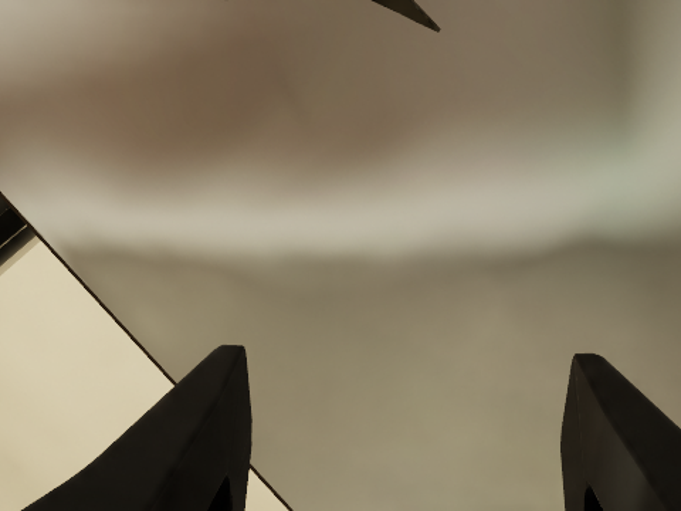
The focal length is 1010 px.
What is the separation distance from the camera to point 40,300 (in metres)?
1.430

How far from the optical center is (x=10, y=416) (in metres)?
1.598

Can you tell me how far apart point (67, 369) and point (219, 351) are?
1442 millimetres

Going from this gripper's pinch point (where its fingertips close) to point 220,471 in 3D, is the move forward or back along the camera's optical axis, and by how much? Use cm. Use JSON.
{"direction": "back", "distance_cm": 1.7}

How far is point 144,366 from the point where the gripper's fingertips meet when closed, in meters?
1.349

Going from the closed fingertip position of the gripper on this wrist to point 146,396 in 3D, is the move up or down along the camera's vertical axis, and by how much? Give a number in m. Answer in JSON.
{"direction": "down", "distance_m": 0.187}

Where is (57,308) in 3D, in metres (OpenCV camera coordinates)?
(-0.397, 0.075, 1.427)

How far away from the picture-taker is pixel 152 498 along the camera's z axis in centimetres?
7.6

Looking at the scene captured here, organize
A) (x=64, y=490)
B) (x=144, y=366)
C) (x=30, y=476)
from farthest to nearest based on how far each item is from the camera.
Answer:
(x=30, y=476) > (x=144, y=366) > (x=64, y=490)

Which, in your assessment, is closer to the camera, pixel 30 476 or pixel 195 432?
pixel 195 432

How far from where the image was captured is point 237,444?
10.9 cm

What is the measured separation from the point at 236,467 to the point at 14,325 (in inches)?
57.02

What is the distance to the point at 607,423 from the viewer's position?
9.2 cm

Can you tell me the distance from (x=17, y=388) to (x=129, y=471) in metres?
1.559

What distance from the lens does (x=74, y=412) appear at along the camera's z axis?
1536 mm

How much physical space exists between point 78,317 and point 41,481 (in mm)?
391

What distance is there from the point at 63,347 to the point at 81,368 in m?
0.041

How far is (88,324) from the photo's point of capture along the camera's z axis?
55.97 inches

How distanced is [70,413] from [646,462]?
153.9 cm

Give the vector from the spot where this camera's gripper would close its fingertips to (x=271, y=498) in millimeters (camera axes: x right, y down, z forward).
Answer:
(-108, 340, 1365)

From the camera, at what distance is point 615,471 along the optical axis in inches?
3.55

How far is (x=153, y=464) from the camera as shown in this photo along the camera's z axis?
0.268 ft

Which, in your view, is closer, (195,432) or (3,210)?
(195,432)

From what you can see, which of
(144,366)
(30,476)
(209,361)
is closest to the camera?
(209,361)

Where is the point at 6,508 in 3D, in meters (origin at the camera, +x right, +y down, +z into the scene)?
(-0.572, 0.433, 1.740)

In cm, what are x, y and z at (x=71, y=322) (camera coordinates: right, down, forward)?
(-37.9, 9.5, 143.2)

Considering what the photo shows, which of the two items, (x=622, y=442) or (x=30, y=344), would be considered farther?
(x=30, y=344)
